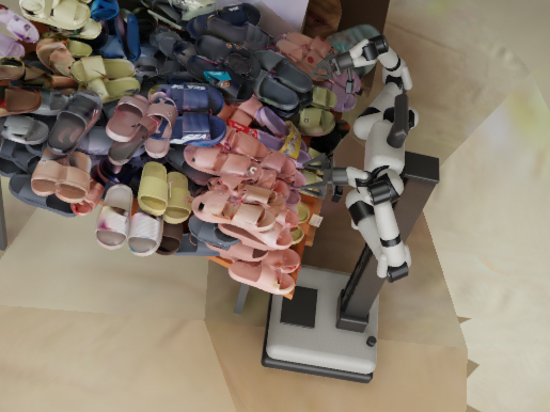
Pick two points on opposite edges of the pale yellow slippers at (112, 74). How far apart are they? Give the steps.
True span: about 22.4 cm
Edge pixels: (79, 84), (135, 68)
Span in the image = sqrt((135 - 79)^2 + (84 - 68)^2) = 58 px
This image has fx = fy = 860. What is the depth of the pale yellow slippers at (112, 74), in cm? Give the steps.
Distance = focal length * true span / span in the image = 860 * 22.4 / 58 = 332.1 cm
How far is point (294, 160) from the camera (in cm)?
318.1
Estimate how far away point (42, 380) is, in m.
3.431
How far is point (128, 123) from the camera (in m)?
2.986
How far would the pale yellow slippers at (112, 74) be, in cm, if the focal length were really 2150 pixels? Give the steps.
Distance = focal length * true span / span in the image = 2150 * 22.4 / 58 = 830.3 cm
